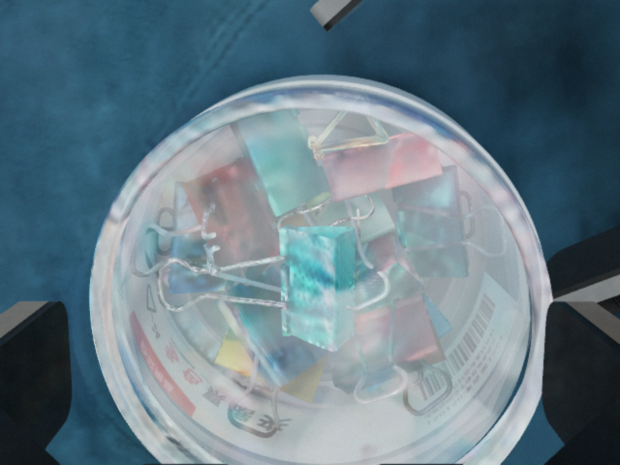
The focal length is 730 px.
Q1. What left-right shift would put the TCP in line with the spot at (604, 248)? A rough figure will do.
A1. Right 7 centimetres.

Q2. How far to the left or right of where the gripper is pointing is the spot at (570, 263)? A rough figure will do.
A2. Right 7 centimetres.

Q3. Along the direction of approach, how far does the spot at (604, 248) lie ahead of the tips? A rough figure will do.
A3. 5 centimetres.

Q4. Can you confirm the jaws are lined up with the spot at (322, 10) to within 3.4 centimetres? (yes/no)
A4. No.

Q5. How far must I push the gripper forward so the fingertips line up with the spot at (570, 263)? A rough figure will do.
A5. 6 centimetres.

